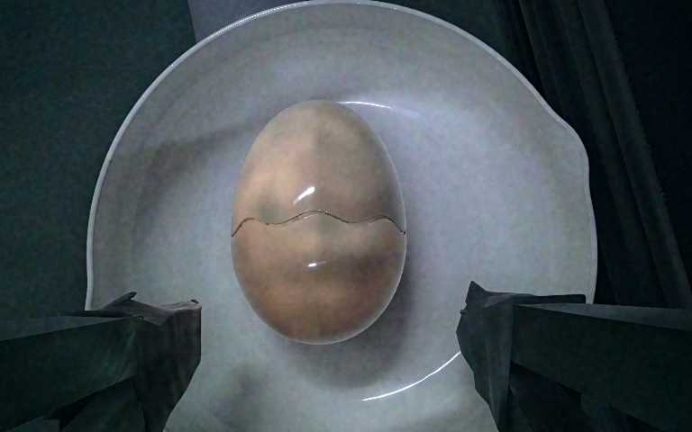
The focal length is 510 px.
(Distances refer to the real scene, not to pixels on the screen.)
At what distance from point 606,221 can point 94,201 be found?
0.126m

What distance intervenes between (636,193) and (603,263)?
0.79 inches

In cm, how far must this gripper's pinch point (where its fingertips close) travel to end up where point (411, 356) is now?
4.1

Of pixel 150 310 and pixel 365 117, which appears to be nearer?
pixel 150 310

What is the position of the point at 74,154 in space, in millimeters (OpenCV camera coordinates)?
(-81, -18, 151)

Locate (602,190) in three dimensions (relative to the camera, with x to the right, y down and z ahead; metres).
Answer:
(0.066, -0.007, 0.131)

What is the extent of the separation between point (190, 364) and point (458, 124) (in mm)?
95

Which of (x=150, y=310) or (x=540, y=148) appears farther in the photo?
(x=540, y=148)

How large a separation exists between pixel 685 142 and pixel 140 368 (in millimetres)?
137

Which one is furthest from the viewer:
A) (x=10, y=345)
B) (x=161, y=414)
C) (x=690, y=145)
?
(x=690, y=145)

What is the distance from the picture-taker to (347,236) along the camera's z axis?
10.4 cm

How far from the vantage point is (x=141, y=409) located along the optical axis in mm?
85

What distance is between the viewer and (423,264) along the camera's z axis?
0.145 meters

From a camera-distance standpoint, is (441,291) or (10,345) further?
(441,291)

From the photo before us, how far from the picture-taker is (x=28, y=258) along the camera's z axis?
0.485 ft

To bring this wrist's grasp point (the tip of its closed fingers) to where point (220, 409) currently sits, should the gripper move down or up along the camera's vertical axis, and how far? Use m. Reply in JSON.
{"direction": "down", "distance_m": 0.030}

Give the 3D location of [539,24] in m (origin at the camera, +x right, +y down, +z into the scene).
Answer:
(0.052, -0.051, 0.137)

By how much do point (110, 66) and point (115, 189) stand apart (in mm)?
52

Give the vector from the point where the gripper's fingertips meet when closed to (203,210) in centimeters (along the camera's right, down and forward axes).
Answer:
(-3.8, -2.2, 3.4)

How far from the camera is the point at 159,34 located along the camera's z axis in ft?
0.511

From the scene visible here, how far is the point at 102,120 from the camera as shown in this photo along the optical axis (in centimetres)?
15.3

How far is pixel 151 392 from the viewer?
8.7 centimetres

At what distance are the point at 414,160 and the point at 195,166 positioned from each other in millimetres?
63

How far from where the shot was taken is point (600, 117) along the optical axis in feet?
0.456

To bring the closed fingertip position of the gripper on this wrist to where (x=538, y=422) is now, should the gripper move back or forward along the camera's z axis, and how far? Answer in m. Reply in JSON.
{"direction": "back", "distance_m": 0.033}

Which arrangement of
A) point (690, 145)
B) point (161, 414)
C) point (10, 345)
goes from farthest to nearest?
point (690, 145) > point (161, 414) > point (10, 345)

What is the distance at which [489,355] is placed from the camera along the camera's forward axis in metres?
0.089
